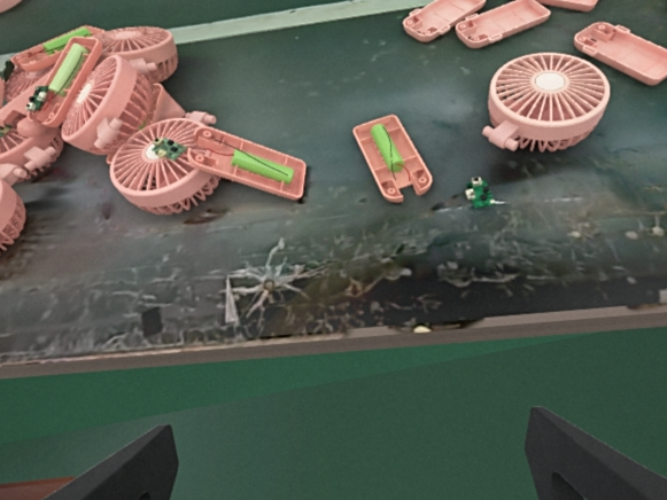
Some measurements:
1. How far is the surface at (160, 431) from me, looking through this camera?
~4.1 in.
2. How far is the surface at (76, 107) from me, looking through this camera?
~15.7 in.
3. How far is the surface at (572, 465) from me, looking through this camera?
~3.3 in.
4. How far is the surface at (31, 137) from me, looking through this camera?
~17.1 in.
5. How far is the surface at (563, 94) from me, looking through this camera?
~12.7 in.
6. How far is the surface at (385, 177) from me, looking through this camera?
~14.5 in.
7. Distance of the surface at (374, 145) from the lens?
~15.2 in.
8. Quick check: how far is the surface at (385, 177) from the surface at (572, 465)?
~12.0 in.
